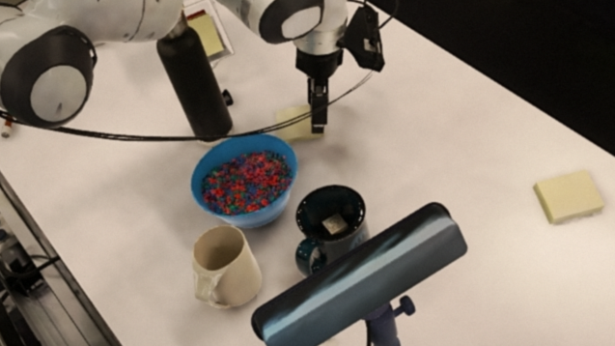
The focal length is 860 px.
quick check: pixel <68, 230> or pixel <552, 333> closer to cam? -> pixel <552, 333>
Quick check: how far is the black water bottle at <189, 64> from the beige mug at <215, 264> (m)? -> 0.33
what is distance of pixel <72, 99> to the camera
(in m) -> 0.97
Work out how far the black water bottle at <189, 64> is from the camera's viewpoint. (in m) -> 1.38
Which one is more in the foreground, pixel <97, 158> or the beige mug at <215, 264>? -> beige mug at <215, 264>
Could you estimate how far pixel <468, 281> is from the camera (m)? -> 1.23
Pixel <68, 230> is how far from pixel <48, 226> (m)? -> 0.04
